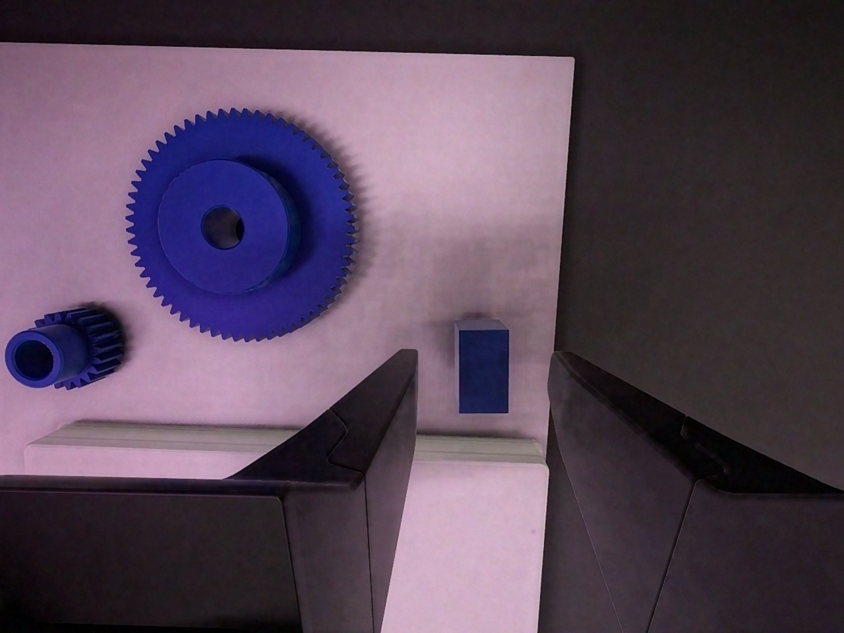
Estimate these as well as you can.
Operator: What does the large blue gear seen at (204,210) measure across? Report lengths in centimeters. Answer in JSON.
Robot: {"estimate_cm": 6.3}
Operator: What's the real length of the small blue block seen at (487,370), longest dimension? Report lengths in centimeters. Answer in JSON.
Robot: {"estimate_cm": 2.4}
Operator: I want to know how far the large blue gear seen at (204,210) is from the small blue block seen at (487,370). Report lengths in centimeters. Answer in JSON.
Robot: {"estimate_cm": 8.1}
